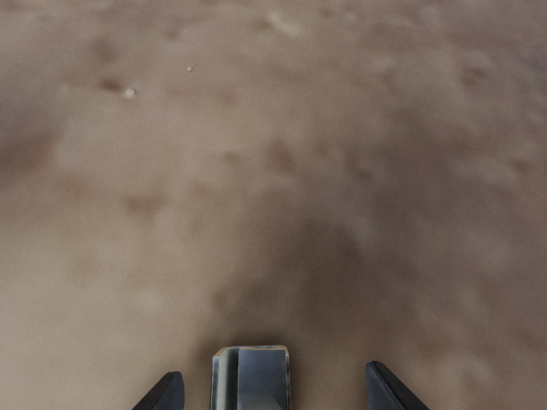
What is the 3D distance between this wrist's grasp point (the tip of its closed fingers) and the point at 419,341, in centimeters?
6.2

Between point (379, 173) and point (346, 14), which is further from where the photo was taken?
point (346, 14)

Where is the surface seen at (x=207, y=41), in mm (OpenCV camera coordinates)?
(-46, -115, 164)

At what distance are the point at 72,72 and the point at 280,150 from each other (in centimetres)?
14.7

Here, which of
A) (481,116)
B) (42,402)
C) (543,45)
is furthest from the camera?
(543,45)

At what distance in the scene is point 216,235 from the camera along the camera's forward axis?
113 millimetres

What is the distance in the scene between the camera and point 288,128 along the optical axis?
0.451 ft

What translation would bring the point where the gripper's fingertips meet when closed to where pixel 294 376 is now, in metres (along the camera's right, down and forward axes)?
(0.008, 0.005, 0.008)

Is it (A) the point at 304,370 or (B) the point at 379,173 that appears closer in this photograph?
(A) the point at 304,370

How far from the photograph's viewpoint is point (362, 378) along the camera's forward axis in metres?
0.093

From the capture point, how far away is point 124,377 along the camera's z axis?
0.092 m

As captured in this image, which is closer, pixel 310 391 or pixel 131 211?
pixel 310 391

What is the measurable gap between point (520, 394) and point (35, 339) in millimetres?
196

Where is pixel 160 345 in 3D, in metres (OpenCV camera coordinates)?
(-0.046, 0.058, 0.096)

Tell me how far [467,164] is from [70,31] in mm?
275

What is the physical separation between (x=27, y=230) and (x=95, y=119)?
6.9 cm

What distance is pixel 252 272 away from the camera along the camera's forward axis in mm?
107

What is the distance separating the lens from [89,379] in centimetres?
9.2

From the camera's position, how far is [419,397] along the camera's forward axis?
0.091 meters

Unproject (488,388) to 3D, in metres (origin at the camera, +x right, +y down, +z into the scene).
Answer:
(0.085, 0.072, 0.092)

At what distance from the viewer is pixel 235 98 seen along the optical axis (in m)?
0.145

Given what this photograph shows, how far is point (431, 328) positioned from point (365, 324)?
2.8 centimetres

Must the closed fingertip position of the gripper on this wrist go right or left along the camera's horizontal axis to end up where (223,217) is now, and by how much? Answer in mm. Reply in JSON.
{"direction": "left", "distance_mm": 26}

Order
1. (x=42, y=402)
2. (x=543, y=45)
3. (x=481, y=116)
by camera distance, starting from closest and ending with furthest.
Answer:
1. (x=42, y=402)
2. (x=481, y=116)
3. (x=543, y=45)

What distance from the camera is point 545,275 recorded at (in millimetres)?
108

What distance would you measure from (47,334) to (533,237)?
22.6 centimetres
